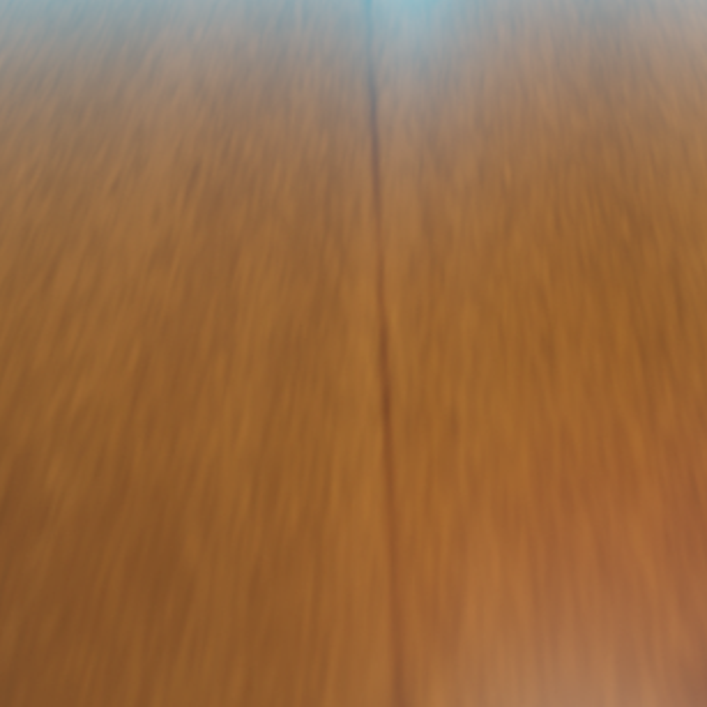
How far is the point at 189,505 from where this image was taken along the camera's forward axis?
27.6cm

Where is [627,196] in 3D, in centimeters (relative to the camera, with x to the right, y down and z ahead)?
(6.3, -3.6, 36.1)

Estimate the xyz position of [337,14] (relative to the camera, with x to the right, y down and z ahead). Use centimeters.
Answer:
(-0.4, -9.3, 44.0)

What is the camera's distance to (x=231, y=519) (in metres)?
0.27

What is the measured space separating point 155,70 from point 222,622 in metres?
0.20

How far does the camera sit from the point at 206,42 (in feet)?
1.40

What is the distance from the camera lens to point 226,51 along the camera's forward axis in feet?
1.38

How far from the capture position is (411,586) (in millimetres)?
259

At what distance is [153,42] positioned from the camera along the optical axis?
42.6cm

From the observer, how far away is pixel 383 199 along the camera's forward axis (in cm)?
36.0

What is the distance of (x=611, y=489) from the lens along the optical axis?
0.28m

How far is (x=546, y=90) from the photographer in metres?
0.40

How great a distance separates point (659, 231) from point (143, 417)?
12.6 centimetres

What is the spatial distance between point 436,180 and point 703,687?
0.16 metres

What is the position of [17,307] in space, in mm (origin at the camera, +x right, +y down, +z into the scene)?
(-68, -9, 326)
